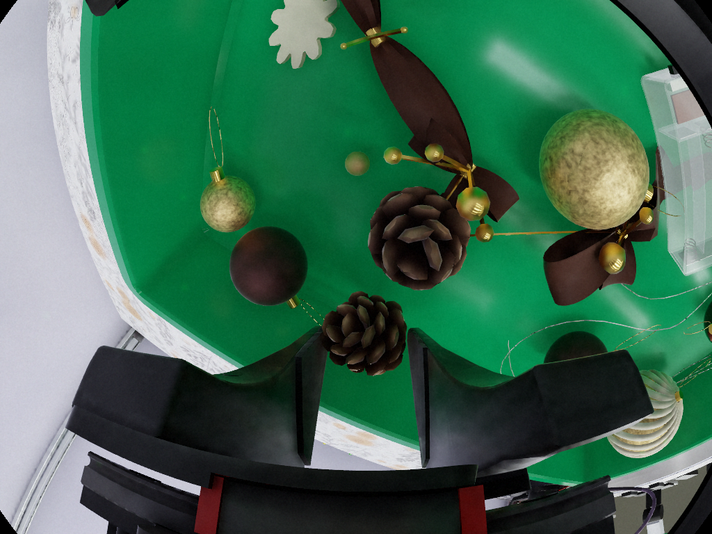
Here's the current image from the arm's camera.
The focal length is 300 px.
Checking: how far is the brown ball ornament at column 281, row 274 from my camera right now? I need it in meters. About 0.128m
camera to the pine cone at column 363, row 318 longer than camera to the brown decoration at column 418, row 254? Yep
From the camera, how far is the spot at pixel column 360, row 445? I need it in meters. About 0.407m
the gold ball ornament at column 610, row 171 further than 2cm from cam Yep
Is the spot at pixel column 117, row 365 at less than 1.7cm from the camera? Nope
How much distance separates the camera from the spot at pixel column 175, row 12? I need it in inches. About 2.4in
